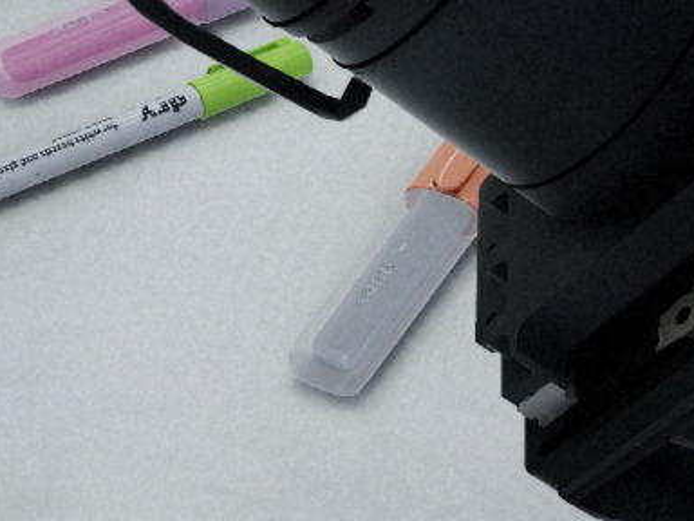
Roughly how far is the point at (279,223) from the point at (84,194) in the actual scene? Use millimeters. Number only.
62
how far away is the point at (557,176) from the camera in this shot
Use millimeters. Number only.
284
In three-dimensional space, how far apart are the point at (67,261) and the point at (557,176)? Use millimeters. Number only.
255
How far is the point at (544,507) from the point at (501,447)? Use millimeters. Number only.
23
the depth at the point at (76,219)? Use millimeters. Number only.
525
